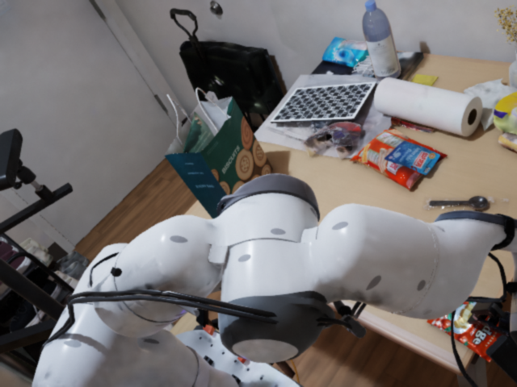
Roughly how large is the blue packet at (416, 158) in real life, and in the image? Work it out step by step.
Actual size ≈ 11.9 cm
Edge pixels: (393, 149), (434, 165)
Size in the image = √((434 − 393)² + (165 − 149)²) = 44 px
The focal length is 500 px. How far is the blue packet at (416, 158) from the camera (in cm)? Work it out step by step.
Depth = focal length × actual size / size in the image = 500 × 11.9 / 44 = 135.2 cm
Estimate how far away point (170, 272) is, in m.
0.52
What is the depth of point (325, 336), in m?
1.93
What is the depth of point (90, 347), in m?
0.66
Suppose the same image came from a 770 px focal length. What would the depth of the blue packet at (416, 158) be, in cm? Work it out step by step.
Depth = focal length × actual size / size in the image = 770 × 11.9 / 44 = 208.2 cm
